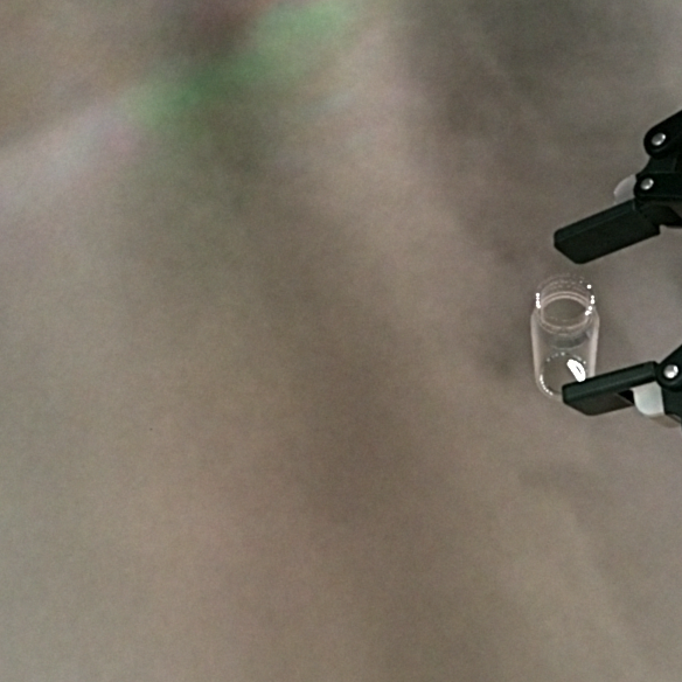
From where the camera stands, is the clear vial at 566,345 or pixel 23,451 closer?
clear vial at 566,345

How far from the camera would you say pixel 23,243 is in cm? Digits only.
47.6

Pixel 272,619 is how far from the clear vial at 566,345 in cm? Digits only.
17.8

